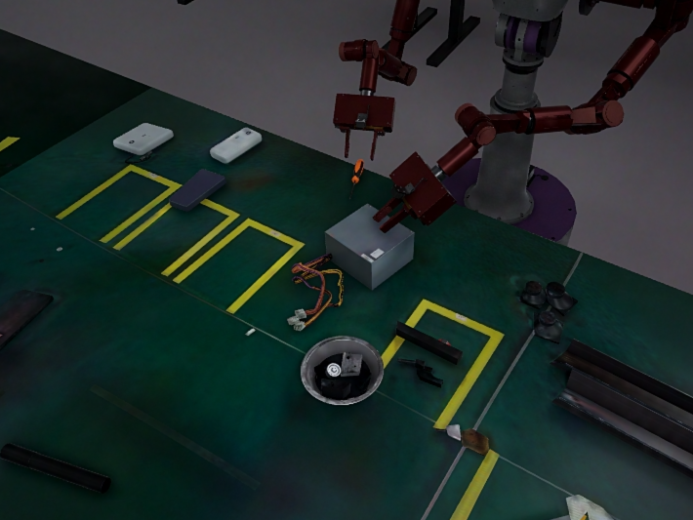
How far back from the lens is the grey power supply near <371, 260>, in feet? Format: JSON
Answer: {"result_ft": 4.6}
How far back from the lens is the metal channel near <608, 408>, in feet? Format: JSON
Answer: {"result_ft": 4.0}
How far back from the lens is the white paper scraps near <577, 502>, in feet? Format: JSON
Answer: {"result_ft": 3.6}
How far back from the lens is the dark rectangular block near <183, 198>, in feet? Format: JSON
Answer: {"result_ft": 5.5}
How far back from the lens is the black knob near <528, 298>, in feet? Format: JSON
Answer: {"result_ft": 4.6}
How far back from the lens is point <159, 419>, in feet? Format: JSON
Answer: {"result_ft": 4.1}
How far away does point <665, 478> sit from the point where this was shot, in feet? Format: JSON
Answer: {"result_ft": 3.7}
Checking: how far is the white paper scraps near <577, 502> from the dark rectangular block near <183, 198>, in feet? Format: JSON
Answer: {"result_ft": 3.9}
